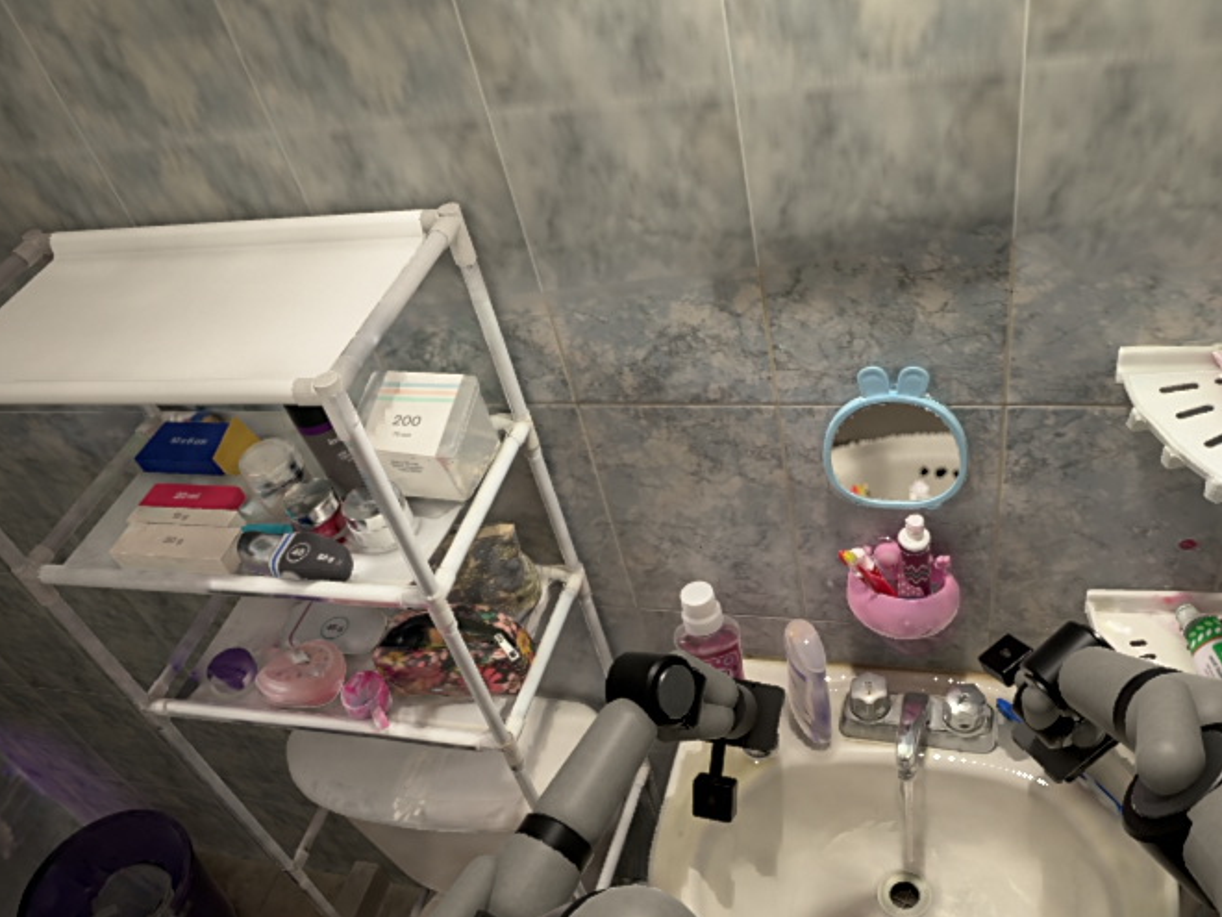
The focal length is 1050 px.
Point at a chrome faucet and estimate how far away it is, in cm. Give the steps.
Location: (911, 725)
Endpoints: (844, 736), (997, 736)
Size in the image = 997 - 844 = 153 px
Physical size: about 16.2 cm
Distance = focal length * physical size / size in the image = 1050 * 16.2 / 153 = 111.2 cm
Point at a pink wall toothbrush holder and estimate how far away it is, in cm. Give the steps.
Location: (872, 604)
Endpoints: (851, 609), (958, 591)
Size in the image = sqrt((958 - 851)^2 + (609 - 591)^2) = 109 px
Physical size: about 11.0 cm
Distance = focal length * physical size / size in the image = 1050 * 11.0 / 109 = 106.0 cm
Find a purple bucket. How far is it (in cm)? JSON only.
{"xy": [143, 893], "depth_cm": 195.9}
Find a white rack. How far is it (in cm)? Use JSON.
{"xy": [106, 315], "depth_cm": 92.3}
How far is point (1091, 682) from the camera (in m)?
0.760
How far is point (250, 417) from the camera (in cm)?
114.4
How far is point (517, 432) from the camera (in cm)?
103.7
